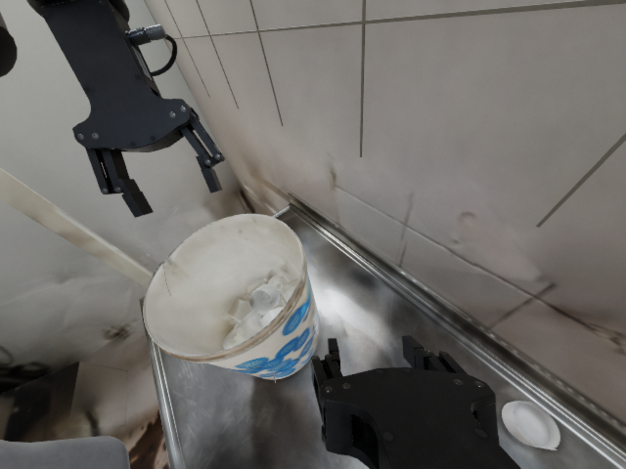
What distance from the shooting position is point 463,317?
404 mm

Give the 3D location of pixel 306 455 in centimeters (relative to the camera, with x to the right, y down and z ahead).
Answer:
(-1.1, 37.3, 35.2)

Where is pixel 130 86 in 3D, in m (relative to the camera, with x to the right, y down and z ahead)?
(-0.140, -0.114, 0.160)

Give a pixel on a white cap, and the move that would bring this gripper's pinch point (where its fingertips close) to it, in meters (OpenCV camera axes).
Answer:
(543, 436), offset (0.294, 0.204, 0.135)

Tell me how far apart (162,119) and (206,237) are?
232 millimetres

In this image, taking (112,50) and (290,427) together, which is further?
(290,427)

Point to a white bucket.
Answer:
(185,298)

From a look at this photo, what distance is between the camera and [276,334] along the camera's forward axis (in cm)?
25.8

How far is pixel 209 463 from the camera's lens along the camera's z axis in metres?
0.364

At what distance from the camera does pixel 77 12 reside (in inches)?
5.70

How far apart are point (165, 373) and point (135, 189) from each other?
48.1 cm

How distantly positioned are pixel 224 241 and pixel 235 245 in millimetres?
23

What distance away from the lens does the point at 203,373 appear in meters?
0.457

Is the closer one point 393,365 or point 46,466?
point 46,466

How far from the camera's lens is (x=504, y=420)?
0.337 meters

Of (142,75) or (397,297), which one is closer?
(142,75)

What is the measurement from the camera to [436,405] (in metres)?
0.096

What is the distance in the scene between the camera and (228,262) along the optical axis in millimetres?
425

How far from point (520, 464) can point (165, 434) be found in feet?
1.952
